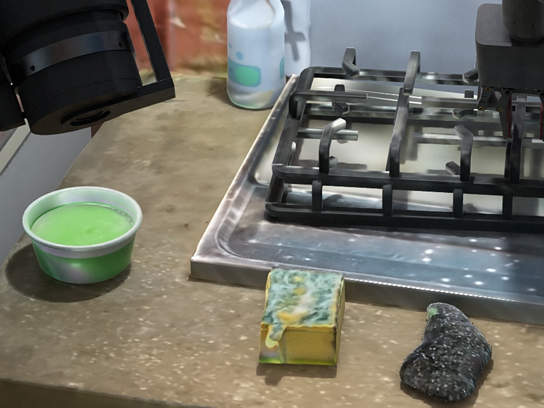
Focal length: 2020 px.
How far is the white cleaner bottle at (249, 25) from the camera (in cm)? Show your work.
Real size: about 6.4 cm
Opposite edges: (227, 25), (284, 25)
Size in the image = 284 - 227 = 57 px
Distance = focal length * real size / size in the image = 2020 * 6.4 / 57 = 226.8 cm
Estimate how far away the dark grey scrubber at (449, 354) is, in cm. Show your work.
Real size: about 6.3 cm
Opposite edges: (422, 341), (482, 370)
Size in the image = sqrt((482 - 422)^2 + (370 - 341)^2) = 67 px
Distance = focal length * real size / size in the image = 2020 * 6.3 / 67 = 189.9 cm
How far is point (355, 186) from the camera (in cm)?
206.7
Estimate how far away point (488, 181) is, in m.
2.054
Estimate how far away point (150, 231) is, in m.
2.089
